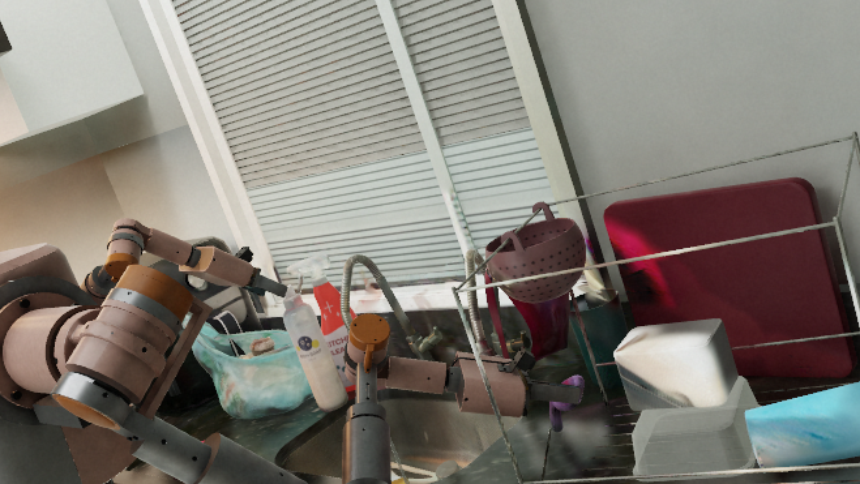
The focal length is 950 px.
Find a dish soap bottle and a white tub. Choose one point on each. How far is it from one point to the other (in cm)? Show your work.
Dish soap bottle: pixel (308, 335), depth: about 181.1 cm
White tub: pixel (667, 378), depth: about 121.5 cm
Offset in the image plane: about 52.5 cm
Depth offset = 181.1 - 121.5 = 59.6 cm
Total distance = sqrt(offset in the image plane^2 + depth offset^2) = sqrt(52.5^2 + 59.6^2) = 79.4 cm
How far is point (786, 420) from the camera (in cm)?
108.4
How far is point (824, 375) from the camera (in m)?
1.314
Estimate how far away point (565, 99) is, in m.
1.484
